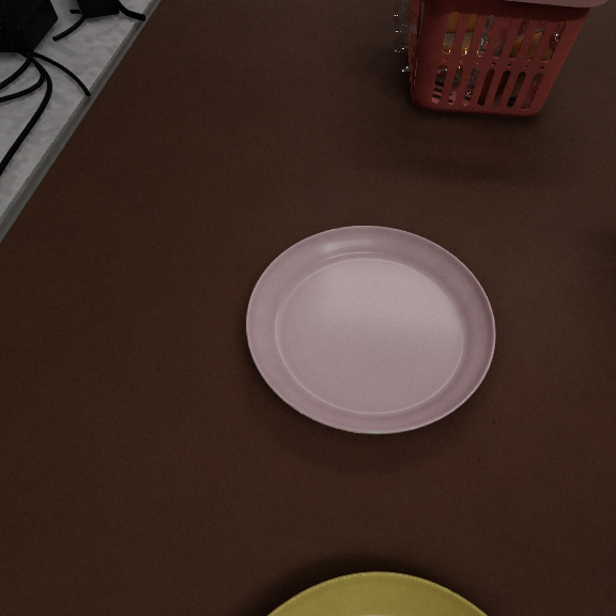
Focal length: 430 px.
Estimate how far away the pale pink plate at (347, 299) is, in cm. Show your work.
Real size ≈ 19.0 cm
Edges: (245, 329), (495, 329)
Size in the image = 495 - 245 = 250 px
Distance = focal length × real size / size in the image = 430 × 19.0 / 250 = 32.7 cm
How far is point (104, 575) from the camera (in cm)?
23.9
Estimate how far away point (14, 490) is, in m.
0.260
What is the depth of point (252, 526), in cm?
25.9
